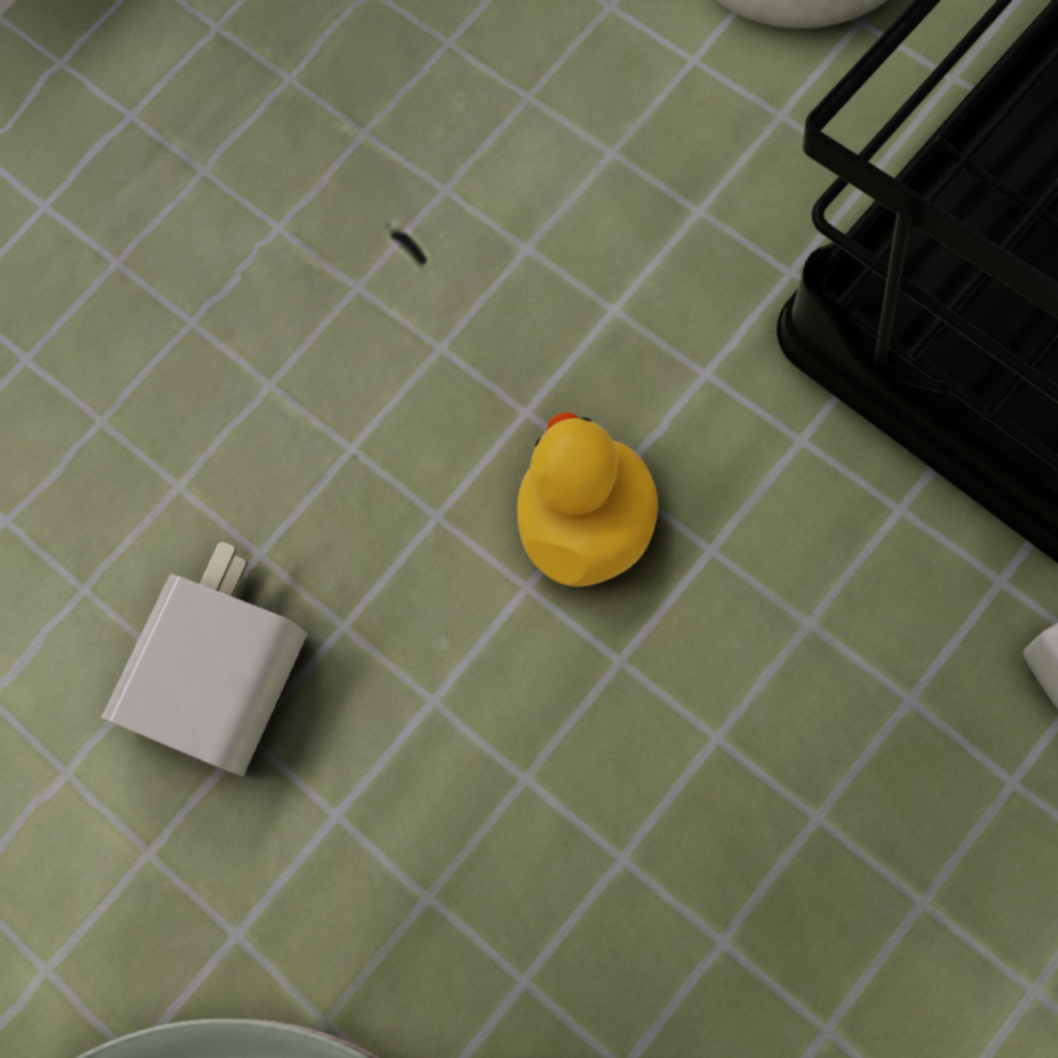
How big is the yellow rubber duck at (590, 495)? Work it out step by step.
True size: about 5.0 cm
Edge pixels: (560, 583), (611, 439)
Size in the image = sqrt((611 - 560)^2 + (583 - 439)^2) = 153 px
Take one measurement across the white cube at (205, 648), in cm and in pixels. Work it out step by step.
True size: about 4.7 cm
Edge pixels: (146, 622), (284, 684)
Size in the image = sqrt((284 - 146)^2 + (684 - 622)^2) = 151 px
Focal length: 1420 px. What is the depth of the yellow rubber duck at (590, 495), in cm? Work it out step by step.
Depth = focal length * true size / size in the image = 1420 * 5.0 / 153 = 46.4 cm
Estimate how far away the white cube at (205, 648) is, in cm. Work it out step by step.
Depth = focal length * true size / size in the image = 1420 * 4.7 / 151 = 44.2 cm
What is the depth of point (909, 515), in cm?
46.3
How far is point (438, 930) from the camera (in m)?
0.441
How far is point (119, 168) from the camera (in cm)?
53.4
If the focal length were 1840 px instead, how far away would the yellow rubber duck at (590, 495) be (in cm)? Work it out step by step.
Depth = focal length * true size / size in the image = 1840 * 5.0 / 153 = 60.1 cm
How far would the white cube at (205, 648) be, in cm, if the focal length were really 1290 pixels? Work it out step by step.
Depth = focal length * true size / size in the image = 1290 * 4.7 / 151 = 40.2 cm
